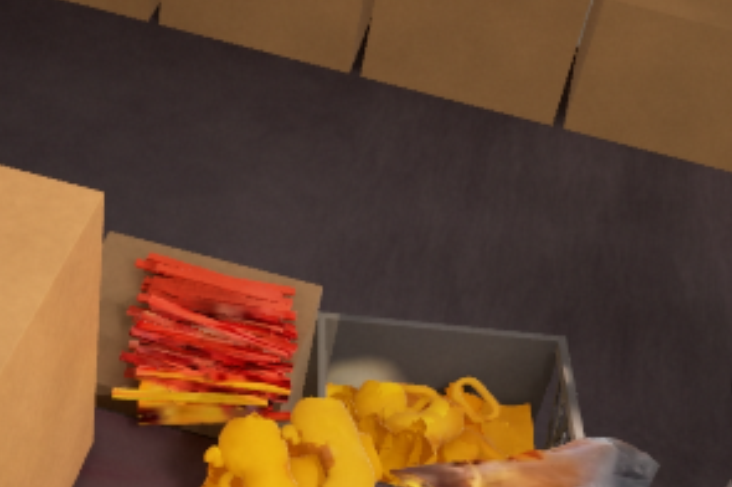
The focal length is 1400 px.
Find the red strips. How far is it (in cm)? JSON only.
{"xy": [222, 334], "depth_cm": 192.6}
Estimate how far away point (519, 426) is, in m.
2.31
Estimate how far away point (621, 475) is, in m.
2.04
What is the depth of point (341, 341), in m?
2.24
